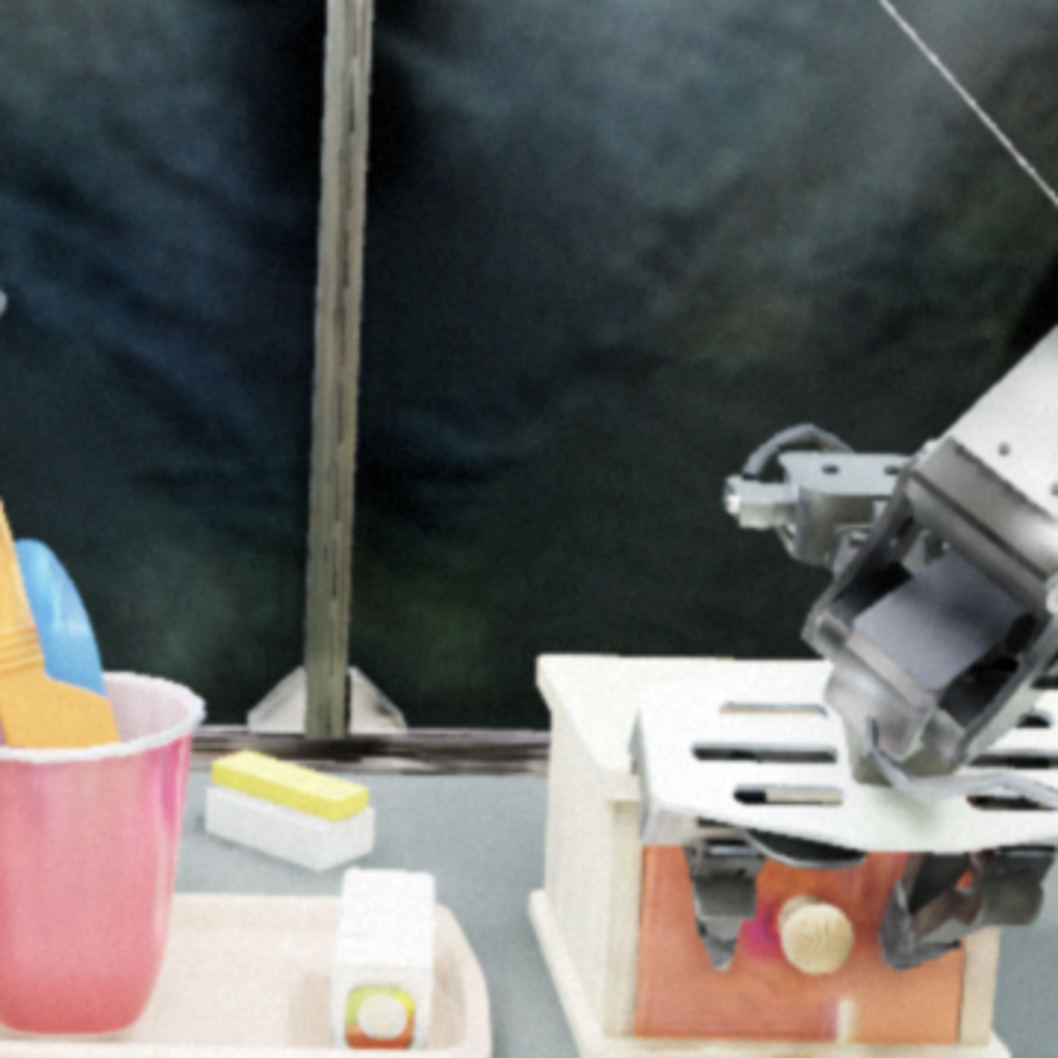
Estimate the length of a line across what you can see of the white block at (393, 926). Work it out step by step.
Actual span ≈ 3.3 cm
Edges: (338, 923), (433, 929)
Span in the image = √((433 − 338)² + (929 − 923)²) = 95 px
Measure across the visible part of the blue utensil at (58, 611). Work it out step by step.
Actual span ≈ 5.6 cm
Edges: (42, 545), (77, 686)
Span in the image = √((77 − 42)² + (686 − 545)²) = 145 px
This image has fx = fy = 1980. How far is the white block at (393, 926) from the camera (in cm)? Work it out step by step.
Depth = focal length × actual span / span in the image = 1980 × 3.3 / 95 = 68.8 cm
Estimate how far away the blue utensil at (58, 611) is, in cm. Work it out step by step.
Depth = focal length × actual span / span in the image = 1980 × 5.6 / 145 = 76.5 cm
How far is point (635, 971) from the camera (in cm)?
68.9
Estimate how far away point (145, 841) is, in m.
0.682
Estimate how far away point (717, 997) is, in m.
0.691
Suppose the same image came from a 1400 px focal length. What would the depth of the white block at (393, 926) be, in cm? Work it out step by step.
Depth = focal length × actual span / span in the image = 1400 × 3.3 / 95 = 48.6 cm
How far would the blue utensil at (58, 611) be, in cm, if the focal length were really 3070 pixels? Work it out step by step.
Depth = focal length × actual span / span in the image = 3070 × 5.6 / 145 = 118.6 cm
